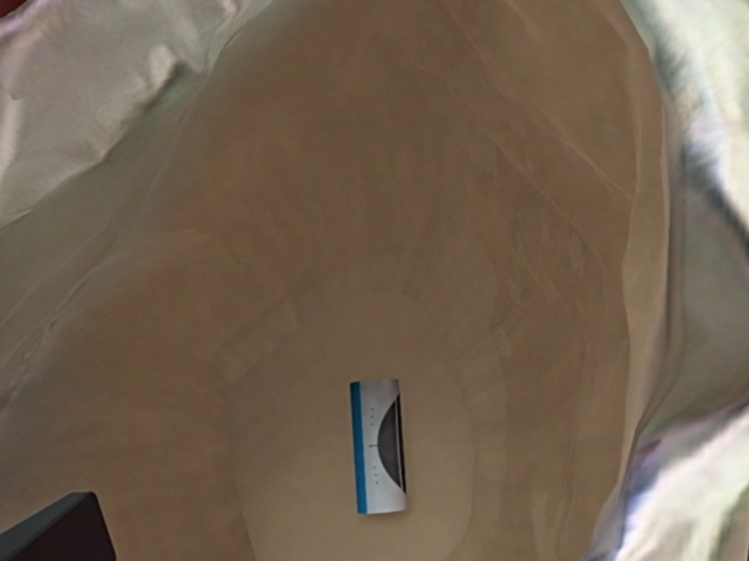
Laterally, the spot at pixel (436, 27) lies away from the gripper tips by 14 millimeters to the left.
The distance between the lens and the spot at pixel (436, 27) is 390 millimeters.
